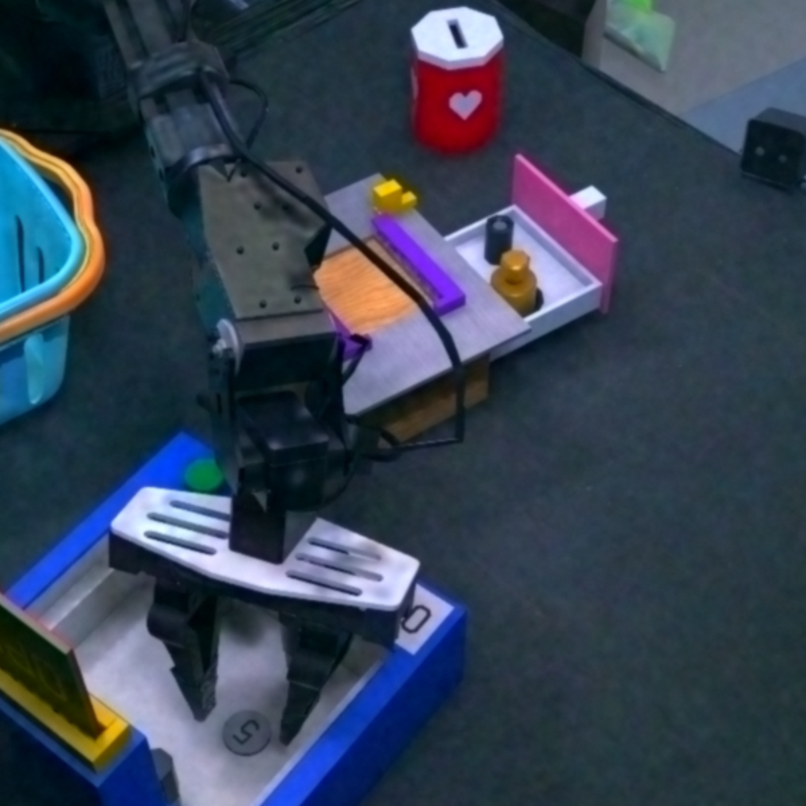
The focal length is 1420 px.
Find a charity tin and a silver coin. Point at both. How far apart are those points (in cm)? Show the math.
Charity tin: at (462, 117), depth ≈ 107.1 cm
Silver coin: at (246, 728), depth ≈ 76.0 cm
Offset in the image plane ≈ 41.9 cm
Depth offset = 107.1 − 76.0 = 31.1 cm
Total distance = √(offset in the image plane² + depth offset²) = √(41.9² + 31.1²) = 52.2 cm
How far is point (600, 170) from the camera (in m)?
1.07
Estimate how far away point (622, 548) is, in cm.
84.9
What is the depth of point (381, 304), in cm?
86.5
